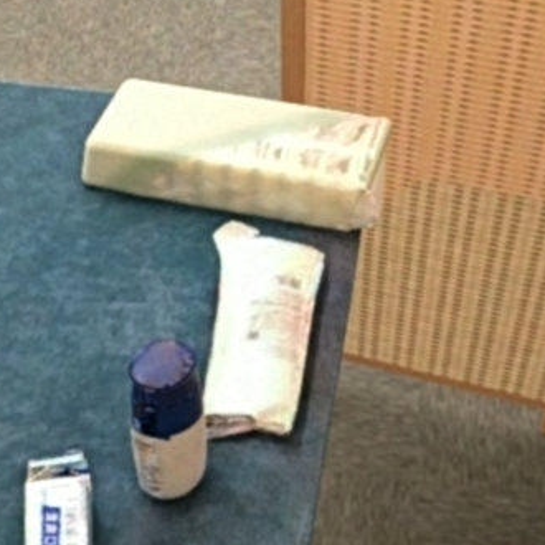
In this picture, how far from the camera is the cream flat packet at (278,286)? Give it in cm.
About 119 centimeters.

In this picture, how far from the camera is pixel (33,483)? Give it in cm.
About 100 centimeters.

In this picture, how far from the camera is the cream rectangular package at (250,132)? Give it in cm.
About 128 centimeters.

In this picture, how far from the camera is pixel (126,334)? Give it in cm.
About 117 centimeters.

